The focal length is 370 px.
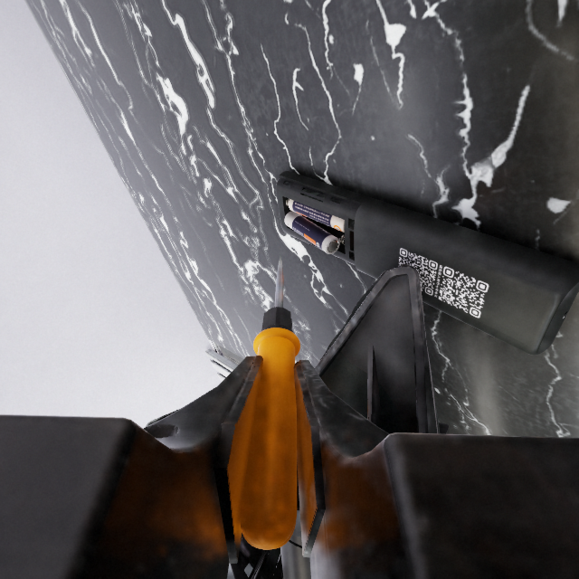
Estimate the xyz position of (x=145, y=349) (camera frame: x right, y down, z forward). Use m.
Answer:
(-0.226, 0.094, 0.581)

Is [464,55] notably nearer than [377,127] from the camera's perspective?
Yes

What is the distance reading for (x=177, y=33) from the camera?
22.9 cm

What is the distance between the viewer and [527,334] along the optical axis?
0.14 meters

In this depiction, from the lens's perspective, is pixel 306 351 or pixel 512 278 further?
pixel 306 351

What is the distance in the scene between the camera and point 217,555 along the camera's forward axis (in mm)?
83

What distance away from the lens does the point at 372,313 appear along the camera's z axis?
166 mm

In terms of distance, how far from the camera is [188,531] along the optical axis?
55 millimetres

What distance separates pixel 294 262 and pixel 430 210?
0.402 feet

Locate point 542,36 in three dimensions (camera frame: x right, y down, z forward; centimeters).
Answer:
(7.1, -7.1, 10.5)

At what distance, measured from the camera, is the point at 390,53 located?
0.456 ft

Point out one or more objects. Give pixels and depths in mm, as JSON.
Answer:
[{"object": "dark battery", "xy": [300, 228], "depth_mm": 212}, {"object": "orange screwdriver", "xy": [270, 430], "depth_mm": 116}]

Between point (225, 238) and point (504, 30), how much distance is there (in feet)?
0.84

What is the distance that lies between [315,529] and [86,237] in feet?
1.74

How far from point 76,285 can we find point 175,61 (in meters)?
0.37

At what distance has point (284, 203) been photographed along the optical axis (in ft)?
0.72

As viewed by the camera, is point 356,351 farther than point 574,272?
Yes

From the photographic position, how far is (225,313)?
44.9 centimetres
